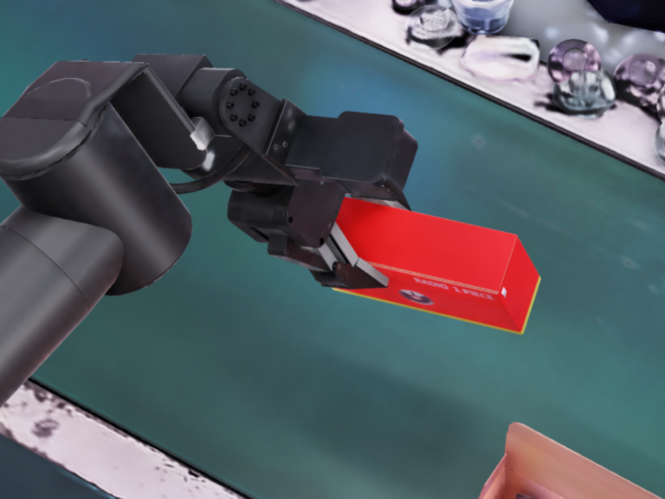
What is the true 3D distance from the white rounded block at [507, 61] to the clear round knob at [427, 35], in m?
approx. 0.07m
What's the camera depth reading for the white rounded block at [507, 61], in m?
approx. 1.90m
Which is closer: the spot at [499, 338], the spot at [262, 224]?
the spot at [262, 224]
